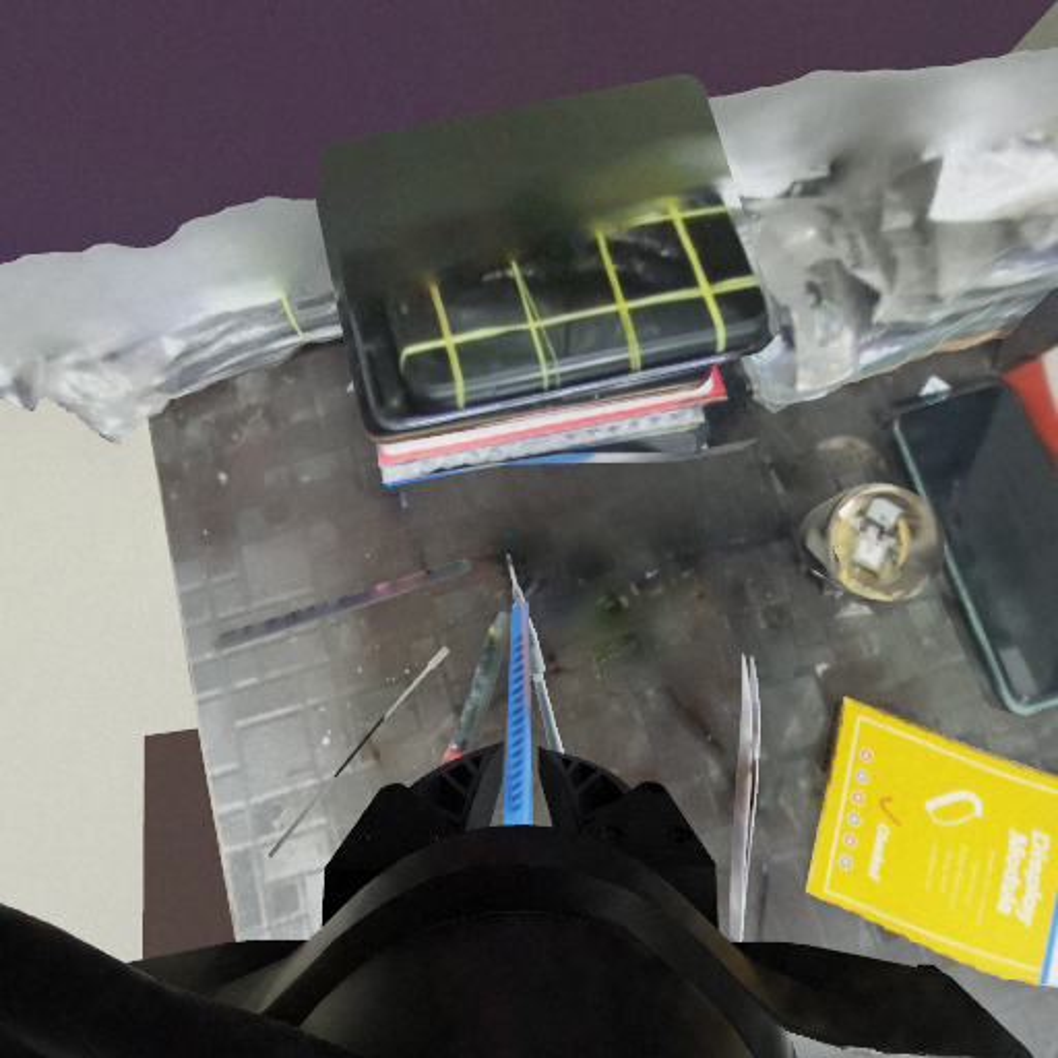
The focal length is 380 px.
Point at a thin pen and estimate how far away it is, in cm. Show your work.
Pixel: (308, 612)
Edges: (213, 644), (470, 564)
Span in pixels = √((470 - 213)² + (644 - 564)²) = 269 px
True span ≈ 13.8 cm
Distance from the camera = focal length × true span / span in pixels = 380 × 13.8 / 269 = 19.5 cm
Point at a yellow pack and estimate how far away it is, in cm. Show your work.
Pixel: (930, 821)
Edges: (913, 942), (985, 750)
Span in pixels = √((985 - 913)² + (942 - 750)²) = 205 px
True span ≈ 9.7 cm
Distance from the camera = focal length × true span / span in pixels = 380 × 9.7 / 205 = 18.0 cm
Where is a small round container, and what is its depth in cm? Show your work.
Pixel: (891, 521)
Edges: (872, 483), (872, 598)
Span in pixels = 598 - 483 = 115 px
True span ≈ 5.6 cm
Distance from the camera = focal length × true span / span in pixels = 380 × 5.6 / 115 = 18.5 cm
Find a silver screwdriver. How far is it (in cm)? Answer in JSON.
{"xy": [548, 720], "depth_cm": 19.3}
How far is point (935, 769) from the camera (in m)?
0.19
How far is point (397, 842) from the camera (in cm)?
8.3
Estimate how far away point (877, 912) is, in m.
0.18
